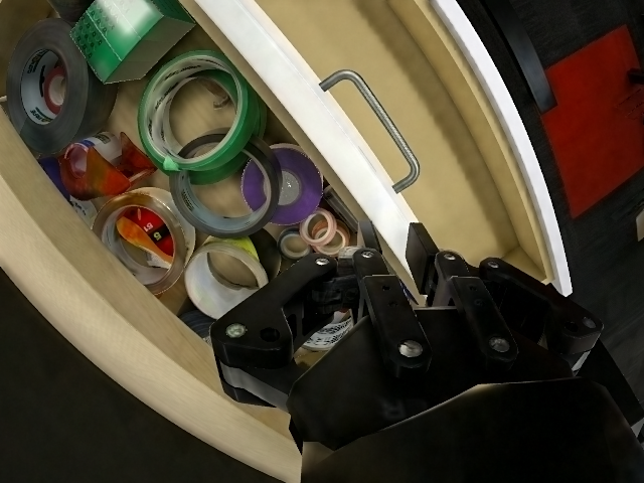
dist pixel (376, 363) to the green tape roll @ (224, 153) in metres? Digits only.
0.181
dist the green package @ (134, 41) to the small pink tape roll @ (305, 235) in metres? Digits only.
0.227
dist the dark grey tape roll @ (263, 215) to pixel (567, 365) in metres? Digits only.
0.236
